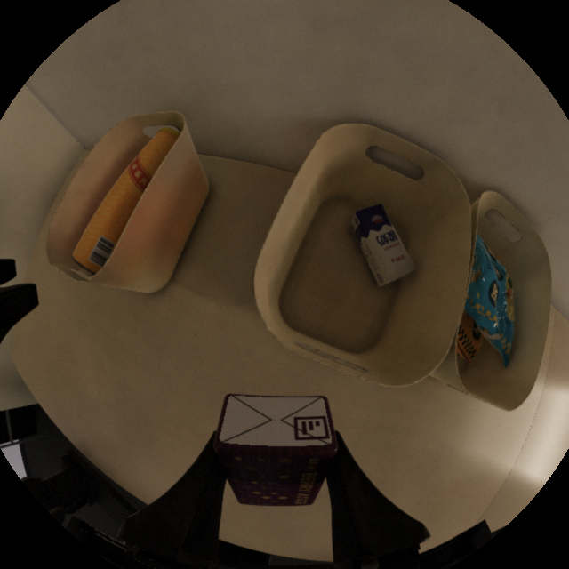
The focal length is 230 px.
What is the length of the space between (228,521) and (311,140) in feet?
2.06

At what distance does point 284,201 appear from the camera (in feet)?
0.58

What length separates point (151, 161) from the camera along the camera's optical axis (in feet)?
0.71

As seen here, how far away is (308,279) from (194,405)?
0.25 metres

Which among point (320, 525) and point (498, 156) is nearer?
point (498, 156)

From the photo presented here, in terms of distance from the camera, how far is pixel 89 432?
0.867ft

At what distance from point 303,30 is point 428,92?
0.422ft

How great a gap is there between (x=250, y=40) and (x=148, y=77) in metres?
0.18

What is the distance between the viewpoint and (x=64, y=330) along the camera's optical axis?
0.30 m

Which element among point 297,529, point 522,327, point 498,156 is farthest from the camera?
point 297,529

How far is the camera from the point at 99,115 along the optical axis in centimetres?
26.1

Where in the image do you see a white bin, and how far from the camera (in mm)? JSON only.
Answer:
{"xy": [422, 313], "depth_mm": 209}

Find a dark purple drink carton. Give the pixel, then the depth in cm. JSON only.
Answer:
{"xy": [284, 458], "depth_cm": 7.0}

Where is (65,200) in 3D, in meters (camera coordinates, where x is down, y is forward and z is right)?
(-0.122, 0.201, -0.317)

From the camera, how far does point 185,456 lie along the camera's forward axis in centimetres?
26.2

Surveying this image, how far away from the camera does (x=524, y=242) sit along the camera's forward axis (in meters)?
0.19

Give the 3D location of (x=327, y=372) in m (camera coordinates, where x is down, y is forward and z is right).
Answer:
(0.119, 0.285, 0.058)

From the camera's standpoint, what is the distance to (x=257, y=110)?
0.763ft

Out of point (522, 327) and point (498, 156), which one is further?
point (522, 327)
